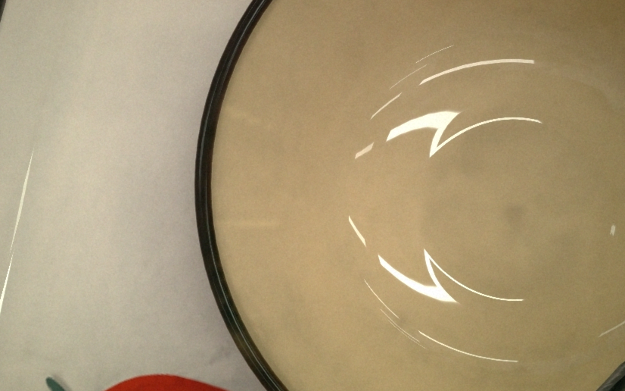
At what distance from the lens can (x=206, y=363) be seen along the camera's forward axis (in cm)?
37.6

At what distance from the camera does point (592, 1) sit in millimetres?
350

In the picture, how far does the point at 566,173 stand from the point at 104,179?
0.110m

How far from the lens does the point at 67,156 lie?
1.265ft

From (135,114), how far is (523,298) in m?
0.104

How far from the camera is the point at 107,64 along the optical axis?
38.8cm

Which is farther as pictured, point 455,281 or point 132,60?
point 132,60

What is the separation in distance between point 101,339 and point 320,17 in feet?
0.326

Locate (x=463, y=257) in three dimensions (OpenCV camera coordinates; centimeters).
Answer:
(3.5, 1.4, 36.3)

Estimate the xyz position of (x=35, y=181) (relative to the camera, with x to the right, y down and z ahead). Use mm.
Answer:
(-67, -3, 385)

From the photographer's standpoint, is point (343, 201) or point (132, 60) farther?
point (132, 60)

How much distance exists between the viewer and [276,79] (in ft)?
1.092

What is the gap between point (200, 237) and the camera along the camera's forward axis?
314mm

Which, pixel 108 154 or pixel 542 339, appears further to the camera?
pixel 108 154

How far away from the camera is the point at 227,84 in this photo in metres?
0.318

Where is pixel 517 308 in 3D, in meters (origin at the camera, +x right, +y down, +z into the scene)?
(0.046, 0.025, 0.360)

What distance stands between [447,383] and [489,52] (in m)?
0.076

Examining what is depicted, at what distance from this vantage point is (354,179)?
1.190ft

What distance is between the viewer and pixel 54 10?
15.20 inches

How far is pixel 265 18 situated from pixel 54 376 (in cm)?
11.1
